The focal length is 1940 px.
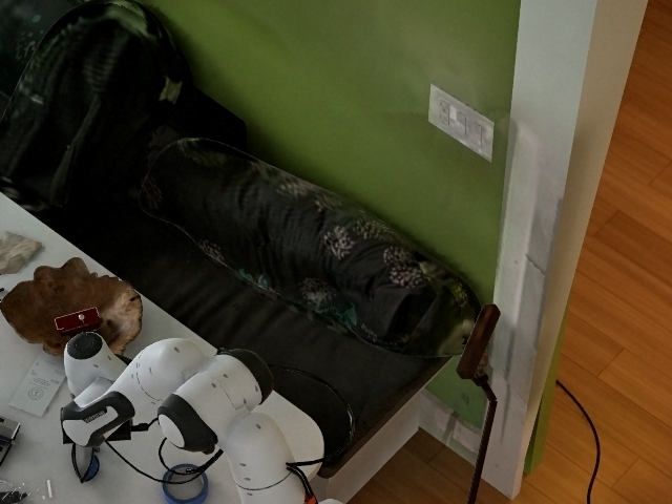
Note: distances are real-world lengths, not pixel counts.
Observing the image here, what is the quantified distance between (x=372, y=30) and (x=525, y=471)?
4.524 ft

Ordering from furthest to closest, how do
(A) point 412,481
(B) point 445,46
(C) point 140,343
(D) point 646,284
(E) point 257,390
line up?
(D) point 646,284, (A) point 412,481, (C) point 140,343, (B) point 445,46, (E) point 257,390

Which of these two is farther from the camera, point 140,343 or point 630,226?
point 630,226

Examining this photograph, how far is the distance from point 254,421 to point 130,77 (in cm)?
148.1

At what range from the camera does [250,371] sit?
337.2 cm

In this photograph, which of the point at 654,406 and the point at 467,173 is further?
the point at 654,406

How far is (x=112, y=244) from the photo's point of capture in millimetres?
4706

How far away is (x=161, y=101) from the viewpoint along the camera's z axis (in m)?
4.631

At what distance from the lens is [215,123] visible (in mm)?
4806

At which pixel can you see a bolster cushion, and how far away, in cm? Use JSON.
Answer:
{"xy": [295, 226], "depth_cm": 450.9}

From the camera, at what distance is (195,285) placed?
4.630 metres

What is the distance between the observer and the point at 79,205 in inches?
183.59

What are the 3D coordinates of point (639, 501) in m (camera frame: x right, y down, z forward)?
(0.763, 0.626, 4.883)

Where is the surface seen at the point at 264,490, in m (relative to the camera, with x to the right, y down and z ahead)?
(-0.124, 0.411, 3.344)

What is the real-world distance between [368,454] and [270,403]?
0.699 m

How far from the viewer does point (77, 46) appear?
15.101 feet

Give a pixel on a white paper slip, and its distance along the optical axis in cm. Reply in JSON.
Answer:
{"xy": [45, 365], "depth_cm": 421.6}

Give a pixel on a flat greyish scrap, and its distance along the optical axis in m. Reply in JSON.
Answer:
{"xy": [13, 261], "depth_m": 4.385}

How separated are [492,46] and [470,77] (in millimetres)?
130

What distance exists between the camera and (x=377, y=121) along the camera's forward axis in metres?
4.299
